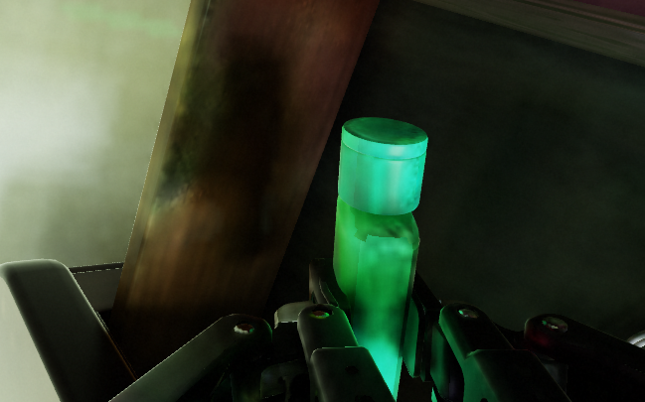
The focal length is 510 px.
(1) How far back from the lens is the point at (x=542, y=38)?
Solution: Approx. 17.8 centimetres.
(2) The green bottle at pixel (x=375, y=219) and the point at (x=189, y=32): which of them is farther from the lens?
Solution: The point at (x=189, y=32).
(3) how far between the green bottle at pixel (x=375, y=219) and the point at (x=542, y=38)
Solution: Approx. 9.5 centimetres.
